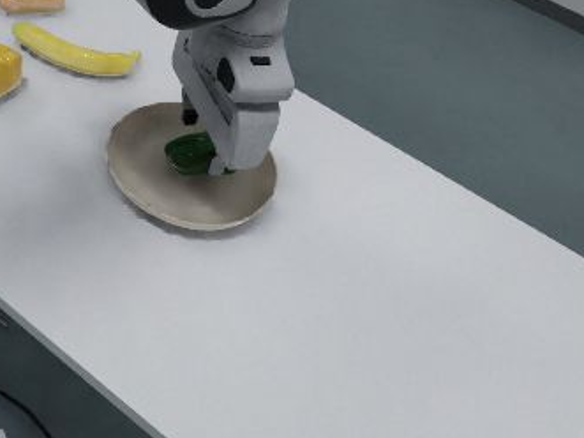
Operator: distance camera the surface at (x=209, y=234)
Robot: 60.6 cm
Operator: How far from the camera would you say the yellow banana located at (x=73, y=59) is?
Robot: 69.6 cm
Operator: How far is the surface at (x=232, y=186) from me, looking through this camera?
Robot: 66.8 cm
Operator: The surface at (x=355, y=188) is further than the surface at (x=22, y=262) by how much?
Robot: 28.3 cm
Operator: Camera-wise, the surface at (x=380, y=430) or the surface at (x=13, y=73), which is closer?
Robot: The surface at (x=380, y=430)
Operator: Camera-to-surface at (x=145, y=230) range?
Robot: 57.3 cm
